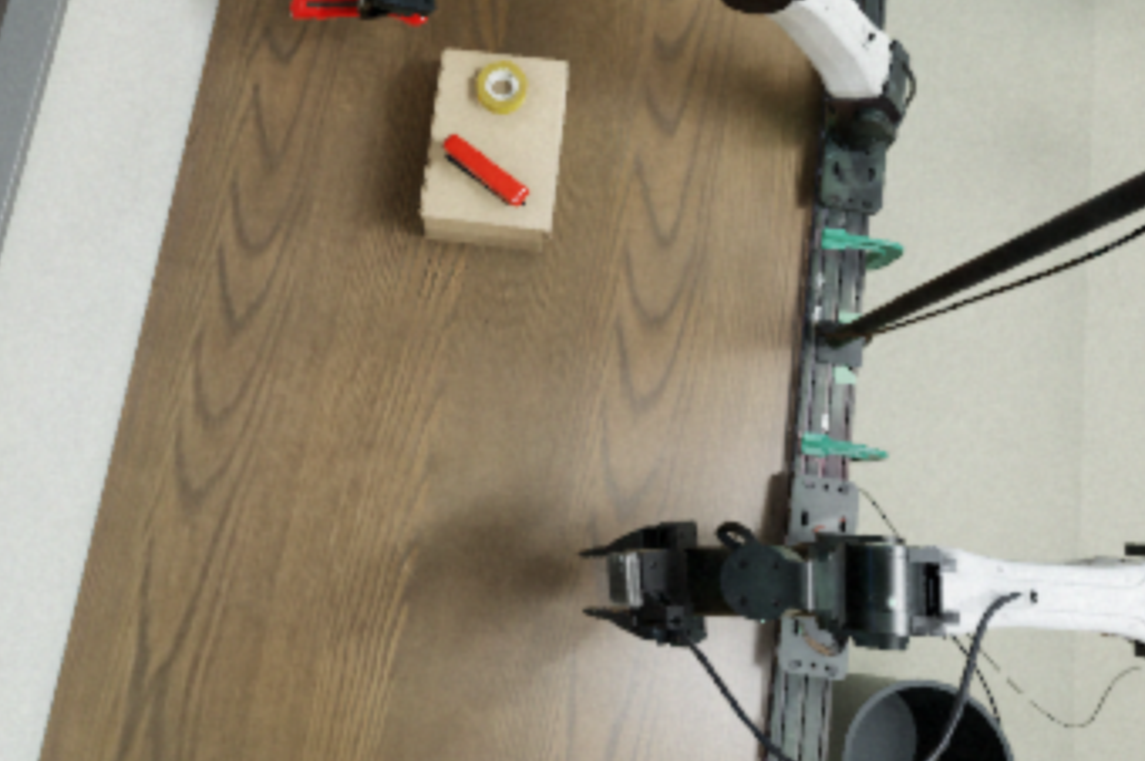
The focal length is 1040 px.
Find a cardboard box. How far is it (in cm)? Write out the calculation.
Position in the image: (503, 139)
Opposite edges: (431, 142), (558, 157)
Size in pixels = √((558 - 431)² + (157 - 142)²) = 128 px
Real size ≈ 13.9 cm
Distance = focal length · real size / size in pixels = 1040 · 13.9 / 128 = 112.9 cm
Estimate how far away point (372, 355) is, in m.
1.181
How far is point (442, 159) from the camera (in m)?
1.125
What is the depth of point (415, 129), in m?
1.242
